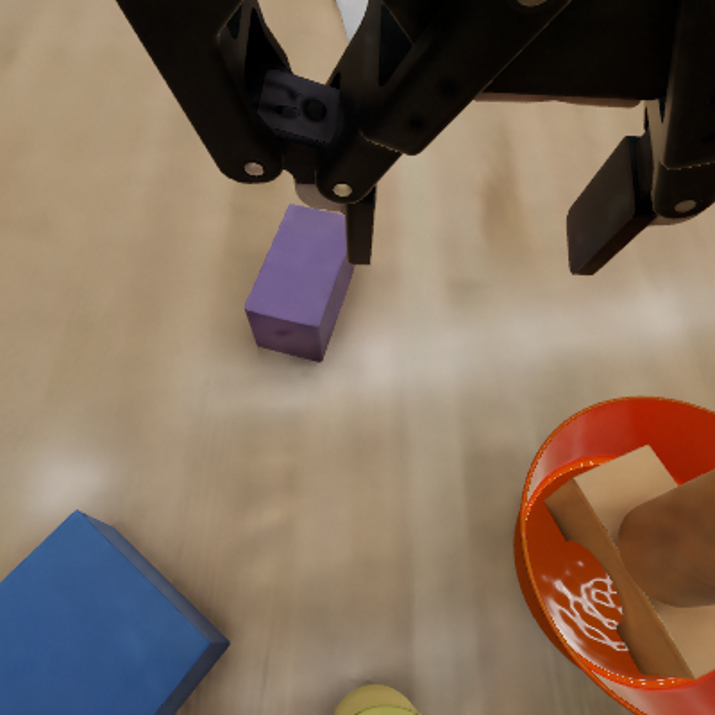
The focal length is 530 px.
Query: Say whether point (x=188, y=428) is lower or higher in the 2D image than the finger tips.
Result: Lower
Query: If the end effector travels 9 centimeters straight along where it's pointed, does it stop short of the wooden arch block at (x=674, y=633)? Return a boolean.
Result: False
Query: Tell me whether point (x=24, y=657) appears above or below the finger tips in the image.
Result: Below
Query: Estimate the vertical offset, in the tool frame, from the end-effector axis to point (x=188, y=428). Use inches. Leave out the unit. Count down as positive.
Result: 1.6
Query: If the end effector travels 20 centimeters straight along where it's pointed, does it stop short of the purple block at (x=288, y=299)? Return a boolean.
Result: False
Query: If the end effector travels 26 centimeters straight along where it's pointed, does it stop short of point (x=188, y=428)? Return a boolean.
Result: False
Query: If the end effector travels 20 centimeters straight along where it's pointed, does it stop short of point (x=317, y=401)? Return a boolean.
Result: False
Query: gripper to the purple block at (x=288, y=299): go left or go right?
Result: left
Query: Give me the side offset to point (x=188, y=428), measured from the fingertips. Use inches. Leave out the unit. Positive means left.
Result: 4.6
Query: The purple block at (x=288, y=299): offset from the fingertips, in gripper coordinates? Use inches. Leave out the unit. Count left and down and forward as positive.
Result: [2.6, -0.7, 3.5]
